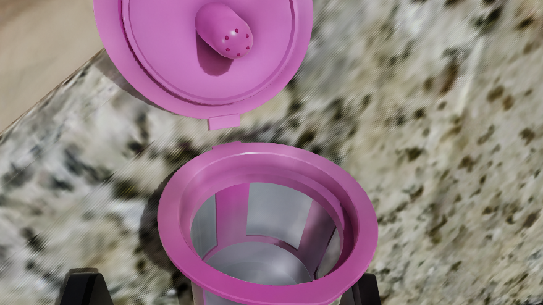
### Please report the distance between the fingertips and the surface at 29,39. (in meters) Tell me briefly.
Looks like 0.260 metres.

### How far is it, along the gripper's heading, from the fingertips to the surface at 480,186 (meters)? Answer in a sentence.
That'd be 0.058 metres.

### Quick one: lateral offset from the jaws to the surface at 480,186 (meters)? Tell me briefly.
Maybe 0.099 metres to the right.

